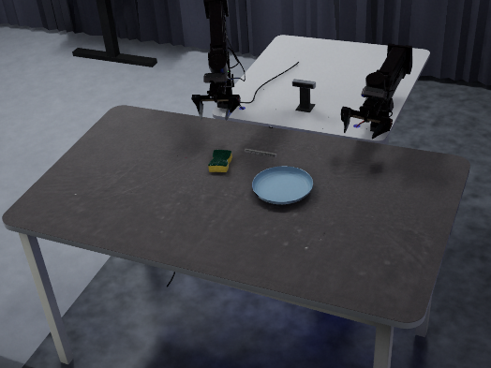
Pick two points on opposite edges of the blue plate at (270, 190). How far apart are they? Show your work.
Real size ≈ 19.6 cm
Opposite edges: (252, 184), (312, 184)
Size in pixels = 312 - 252 = 60 px
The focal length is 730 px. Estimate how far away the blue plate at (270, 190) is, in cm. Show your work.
Depth = focal length · real size / size in pixels = 730 · 19.6 / 60 = 238.5 cm
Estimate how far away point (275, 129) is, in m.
2.692
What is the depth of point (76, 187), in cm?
253.9
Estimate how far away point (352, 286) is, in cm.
201.7
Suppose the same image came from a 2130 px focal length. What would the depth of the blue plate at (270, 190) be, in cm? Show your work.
Depth = focal length · real size / size in pixels = 2130 · 19.6 / 60 = 695.8 cm
